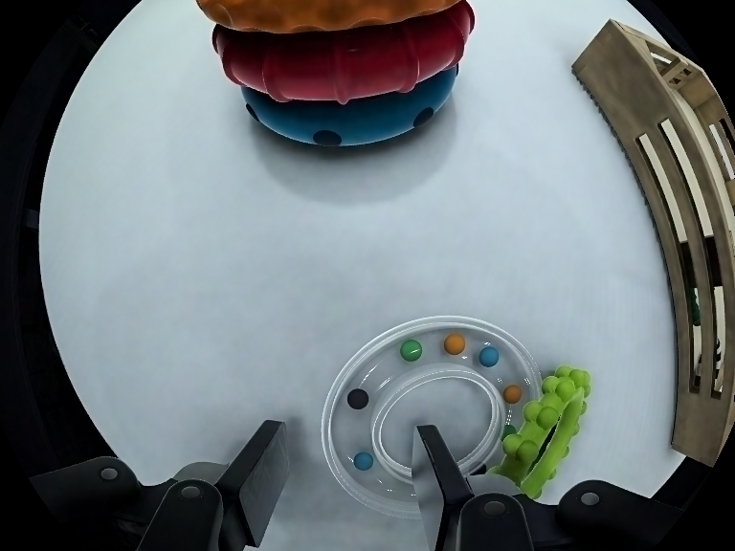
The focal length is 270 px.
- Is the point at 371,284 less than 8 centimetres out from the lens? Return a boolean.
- false
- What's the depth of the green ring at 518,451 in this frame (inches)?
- approximately 2.3 inches
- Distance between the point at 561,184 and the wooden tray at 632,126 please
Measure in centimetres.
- approximately 7.8 centimetres
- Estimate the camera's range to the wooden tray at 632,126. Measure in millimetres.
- approximately 88 millimetres
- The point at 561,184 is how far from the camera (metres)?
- approximately 0.102 metres
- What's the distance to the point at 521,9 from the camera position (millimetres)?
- approximately 114 millimetres
